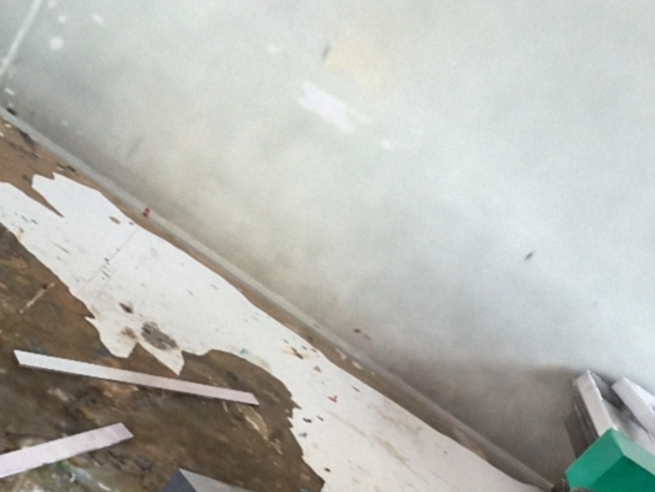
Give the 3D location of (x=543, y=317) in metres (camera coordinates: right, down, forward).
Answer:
(0.248, 0.087, 1.194)

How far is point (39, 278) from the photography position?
86.6 cm

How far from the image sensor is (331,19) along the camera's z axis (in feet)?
3.663

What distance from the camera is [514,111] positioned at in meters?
1.133

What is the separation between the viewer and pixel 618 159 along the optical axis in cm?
114.0

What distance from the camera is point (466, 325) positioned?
120.2 cm

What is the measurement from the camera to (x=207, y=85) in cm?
114.3

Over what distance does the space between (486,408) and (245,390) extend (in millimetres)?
406

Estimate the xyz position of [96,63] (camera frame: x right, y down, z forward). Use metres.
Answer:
(-0.268, -0.210, 1.143)

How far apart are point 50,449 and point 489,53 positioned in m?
0.676

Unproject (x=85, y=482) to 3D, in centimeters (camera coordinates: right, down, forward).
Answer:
(-16.8, 16.5, 65.8)

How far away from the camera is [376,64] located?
1.127 metres

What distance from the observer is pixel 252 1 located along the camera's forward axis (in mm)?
1116

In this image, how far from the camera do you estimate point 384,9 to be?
1.111 m
